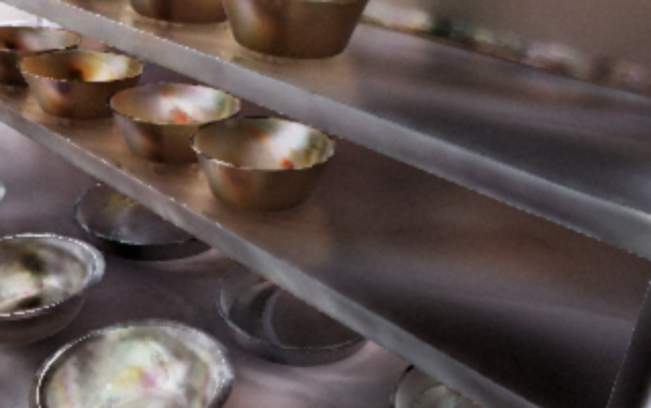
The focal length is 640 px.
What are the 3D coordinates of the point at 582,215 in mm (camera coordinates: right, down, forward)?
(149, 7, 361)

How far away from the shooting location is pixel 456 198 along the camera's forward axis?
69.4cm

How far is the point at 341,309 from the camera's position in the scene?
20.32 inches

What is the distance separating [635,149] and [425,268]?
0.205m

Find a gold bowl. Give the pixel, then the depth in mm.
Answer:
(296, 156), 699 mm

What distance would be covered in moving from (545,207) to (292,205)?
0.981ft

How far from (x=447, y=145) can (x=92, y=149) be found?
45.8 cm

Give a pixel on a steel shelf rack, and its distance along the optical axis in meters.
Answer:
(456, 243), 0.604 meters

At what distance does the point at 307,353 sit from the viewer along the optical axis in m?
0.641

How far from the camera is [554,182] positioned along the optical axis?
1.205 ft

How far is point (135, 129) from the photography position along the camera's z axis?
2.214 feet

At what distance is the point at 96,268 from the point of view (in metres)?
0.688

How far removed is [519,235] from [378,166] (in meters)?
0.198

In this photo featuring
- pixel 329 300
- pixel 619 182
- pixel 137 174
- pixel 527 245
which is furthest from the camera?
pixel 137 174

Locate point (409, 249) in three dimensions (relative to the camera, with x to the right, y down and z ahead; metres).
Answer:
(0.077, 0.042, 0.586)

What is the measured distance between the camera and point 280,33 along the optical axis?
538 mm

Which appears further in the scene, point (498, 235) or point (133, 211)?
point (133, 211)

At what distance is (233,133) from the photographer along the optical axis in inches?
27.23

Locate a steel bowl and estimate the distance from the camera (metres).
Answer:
(25, 296), 0.729 metres

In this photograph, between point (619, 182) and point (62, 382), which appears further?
point (62, 382)
